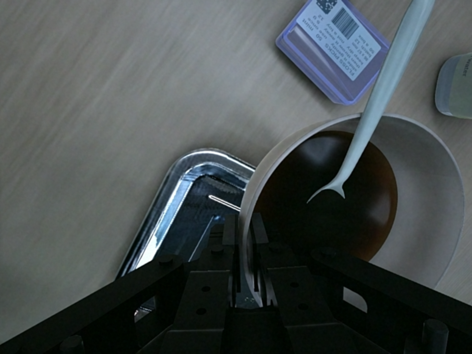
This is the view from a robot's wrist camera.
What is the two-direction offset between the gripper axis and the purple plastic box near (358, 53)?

Shift 9.1 cm right and 10.2 cm up.

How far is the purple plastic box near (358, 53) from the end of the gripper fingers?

I estimate 17.2 cm.

